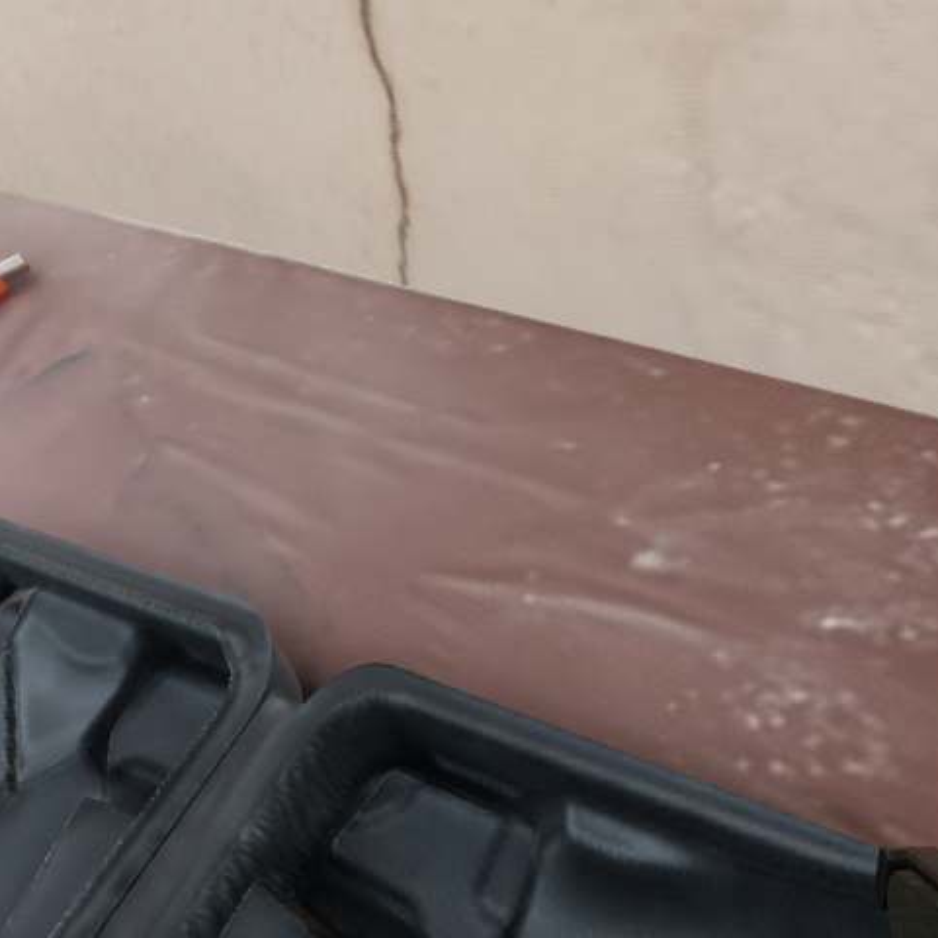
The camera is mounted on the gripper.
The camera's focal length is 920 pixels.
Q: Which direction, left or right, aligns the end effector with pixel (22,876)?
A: Left.
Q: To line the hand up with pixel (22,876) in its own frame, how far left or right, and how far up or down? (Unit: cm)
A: Left 9.8cm, down 9.2cm.
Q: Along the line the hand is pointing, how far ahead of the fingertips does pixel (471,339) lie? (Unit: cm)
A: About 24.1cm.
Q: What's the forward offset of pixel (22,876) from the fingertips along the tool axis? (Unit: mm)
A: About 98mm.
